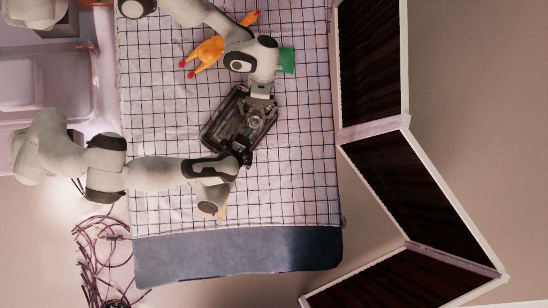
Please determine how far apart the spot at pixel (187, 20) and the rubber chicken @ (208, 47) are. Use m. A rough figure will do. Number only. 0.3
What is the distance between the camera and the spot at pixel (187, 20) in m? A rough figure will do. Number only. 4.1
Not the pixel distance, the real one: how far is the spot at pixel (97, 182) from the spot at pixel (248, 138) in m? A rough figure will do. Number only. 0.7
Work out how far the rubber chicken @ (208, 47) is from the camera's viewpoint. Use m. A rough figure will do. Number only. 4.5
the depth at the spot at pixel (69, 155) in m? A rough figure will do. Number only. 3.9
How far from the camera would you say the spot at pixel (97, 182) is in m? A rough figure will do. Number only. 3.9
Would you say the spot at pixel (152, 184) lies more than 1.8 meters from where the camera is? yes
